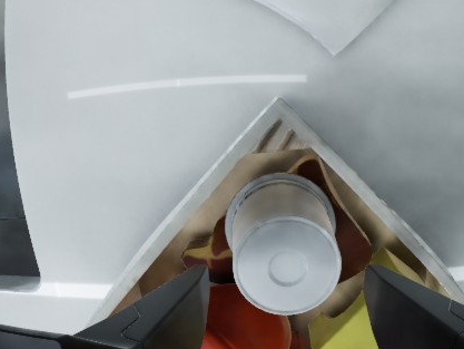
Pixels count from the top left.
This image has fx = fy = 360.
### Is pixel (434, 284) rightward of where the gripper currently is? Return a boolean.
True

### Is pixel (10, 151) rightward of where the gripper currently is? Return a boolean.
False

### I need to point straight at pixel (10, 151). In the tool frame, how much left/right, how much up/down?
It's 11.5 inches to the left and 0.7 inches up in the gripper's frame.

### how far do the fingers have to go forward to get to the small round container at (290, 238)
0.3 inches or so.

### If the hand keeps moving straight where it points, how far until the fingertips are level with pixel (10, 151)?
About 9.3 inches, forward only.

